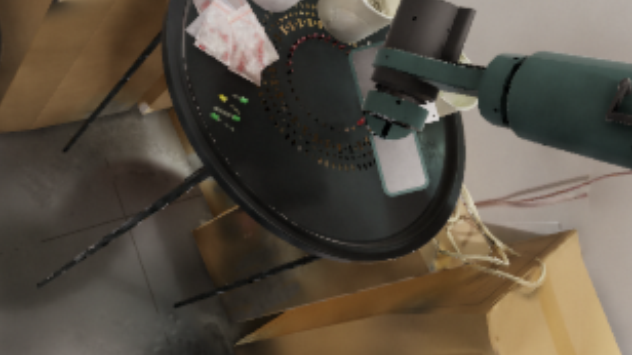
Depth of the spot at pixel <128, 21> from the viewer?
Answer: 102 cm.
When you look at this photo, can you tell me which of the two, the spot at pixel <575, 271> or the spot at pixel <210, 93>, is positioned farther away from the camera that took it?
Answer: The spot at pixel <575, 271>.
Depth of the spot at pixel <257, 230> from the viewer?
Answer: 133 cm.
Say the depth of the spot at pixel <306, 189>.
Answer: 75 cm.
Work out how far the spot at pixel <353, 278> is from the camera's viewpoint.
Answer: 117 cm.
